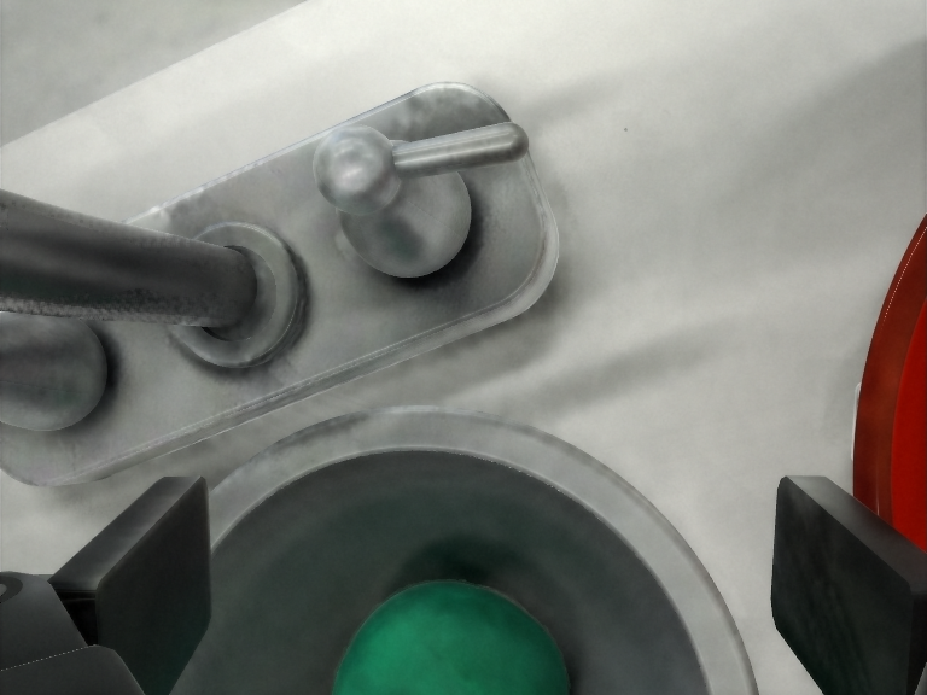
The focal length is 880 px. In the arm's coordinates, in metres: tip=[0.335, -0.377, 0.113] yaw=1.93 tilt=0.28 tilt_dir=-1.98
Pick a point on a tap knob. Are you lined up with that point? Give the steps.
Tap knob: pixel (403, 218)
Going straight down, the gripper lands at: (551, 468)
Gap right in the image ~ -0.025 m
Gap up in the image ~ 0.054 m
Image right, in the arm's axes = (cos(yaw), sin(yaw)) = (cos(1.93), sin(1.93)) = (-0.352, 0.936)
Image up, in the arm's axes = (-sin(yaw), cos(yaw)) = (-0.936, -0.352)
Move = gap right * image right + gap up * image up = -0.025 * (-0.352, 0.936) + 0.054 * (-0.936, -0.352) = (-0.042, -0.042) m
Goal = tip + move = (0.335, -0.377) + (-0.042, -0.042) = (0.293, -0.419) m
Distance to move = sqrt((-0.042)**2 + (-0.042)**2) = 0.059 m
Lined up (within 0.02 m)? 0.059 >= 0.02, so no
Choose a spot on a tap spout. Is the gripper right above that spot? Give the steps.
Tap spout: pixel (165, 272)
Going straight down, the gripper lands at: (551, 468)
Gap right in the image ~ -0.068 m
Gap up in the image ~ 0.043 m
Image right, in the arm's axes = (cos(yaw), sin(yaw)) = (cos(1.93), sin(1.93)) = (-0.352, 0.936)
Image up, in the arm's axes = (-sin(yaw), cos(yaw)) = (-0.936, -0.352)
Move = gap right * image right + gap up * image up = -0.068 * (-0.352, 0.936) + 0.043 * (-0.936, -0.352) = (-0.016, -0.079) m
Goal = tip + move = (0.335, -0.377) + (-0.016, -0.079) = (0.319, -0.456) m
Distance to move = sqrt((-0.016)**2 + (-0.079)**2) = 0.081 m
Lined up (within 0.02 m)? 0.081 >= 0.02, so no
